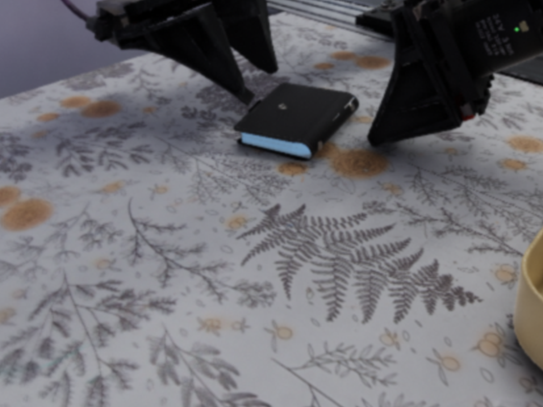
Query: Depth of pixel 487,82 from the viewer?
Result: approximately 0.433 m
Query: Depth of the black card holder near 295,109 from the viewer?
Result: approximately 0.511 m
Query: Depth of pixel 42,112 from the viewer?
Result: approximately 0.585 m
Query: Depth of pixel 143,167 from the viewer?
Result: approximately 0.482 m
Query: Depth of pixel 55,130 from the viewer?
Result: approximately 0.548 m
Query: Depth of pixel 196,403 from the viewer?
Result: approximately 0.292 m
